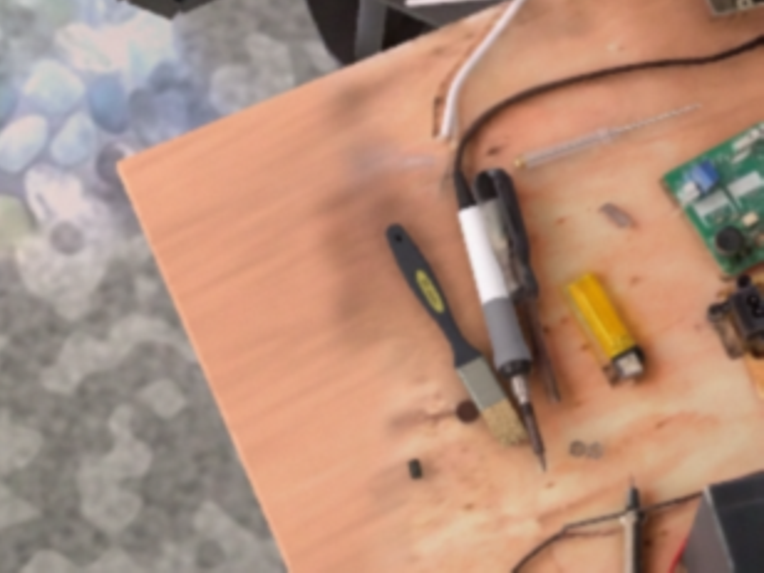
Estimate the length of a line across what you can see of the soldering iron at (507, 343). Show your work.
Real size ≈ 20.7 cm
Edges: (451, 174), (545, 457)
Apparent size = √((545 − 451)² + (457 − 174)²) = 298 px
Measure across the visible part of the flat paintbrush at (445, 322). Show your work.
Real size ≈ 17.0 cm
Edges: (389, 226), (516, 443)
Apparent size = √((516 − 389)² + (443 − 226)²) = 251 px
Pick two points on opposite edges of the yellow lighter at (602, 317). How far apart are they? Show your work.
Real size ≈ 7.7 cm
Edges: (580, 278), (637, 375)
Apparent size = √((637 − 580)² + (375 − 278)²) = 113 px
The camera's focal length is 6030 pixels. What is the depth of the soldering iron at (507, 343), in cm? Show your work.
Depth = focal length × real size ÷ apparent size = 6030 × 20.7 ÷ 298 = 418.9 cm
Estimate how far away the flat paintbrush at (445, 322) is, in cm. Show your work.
Depth = focal length × real size ÷ apparent size = 6030 × 17.0 ÷ 251 = 408.4 cm
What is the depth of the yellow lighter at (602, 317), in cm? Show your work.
Depth = focal length × real size ÷ apparent size = 6030 × 7.7 ÷ 113 = 410.9 cm
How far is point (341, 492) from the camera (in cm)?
398.4
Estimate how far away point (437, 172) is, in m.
4.063
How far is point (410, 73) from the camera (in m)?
4.090
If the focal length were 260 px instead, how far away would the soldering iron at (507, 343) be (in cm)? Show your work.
Depth = focal length × real size ÷ apparent size = 260 × 20.7 ÷ 298 = 18.1 cm
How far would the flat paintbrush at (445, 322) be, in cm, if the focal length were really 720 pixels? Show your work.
Depth = focal length × real size ÷ apparent size = 720 × 17.0 ÷ 251 = 48.8 cm
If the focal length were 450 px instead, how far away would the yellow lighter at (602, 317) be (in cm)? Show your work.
Depth = focal length × real size ÷ apparent size = 450 × 7.7 ÷ 113 = 30.7 cm
